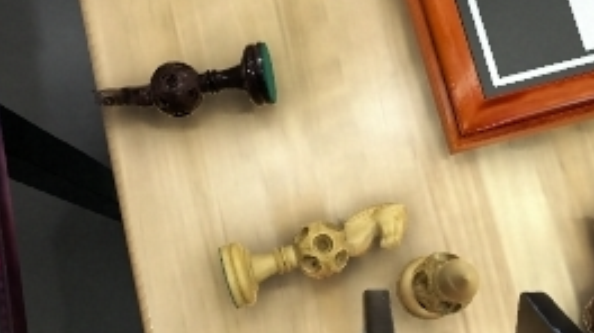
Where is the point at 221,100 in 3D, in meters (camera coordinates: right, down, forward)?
(-0.037, -0.033, 0.303)

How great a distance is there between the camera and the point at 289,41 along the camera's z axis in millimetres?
308

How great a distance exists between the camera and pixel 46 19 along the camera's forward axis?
145.1 centimetres

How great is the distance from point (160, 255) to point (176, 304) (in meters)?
0.026

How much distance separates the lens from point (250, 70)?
273 mm

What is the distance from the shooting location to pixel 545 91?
0.880 feet

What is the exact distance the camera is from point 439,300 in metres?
0.214

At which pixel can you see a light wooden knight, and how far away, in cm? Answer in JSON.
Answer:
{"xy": [331, 253], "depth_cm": 25.3}

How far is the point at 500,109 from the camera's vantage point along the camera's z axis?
269 mm

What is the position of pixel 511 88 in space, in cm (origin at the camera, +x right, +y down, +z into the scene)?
(10.1, -3.5, 26.9)

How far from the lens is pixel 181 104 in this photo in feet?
0.925

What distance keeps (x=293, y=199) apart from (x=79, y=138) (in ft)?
3.910

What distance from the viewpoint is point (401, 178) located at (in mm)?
284
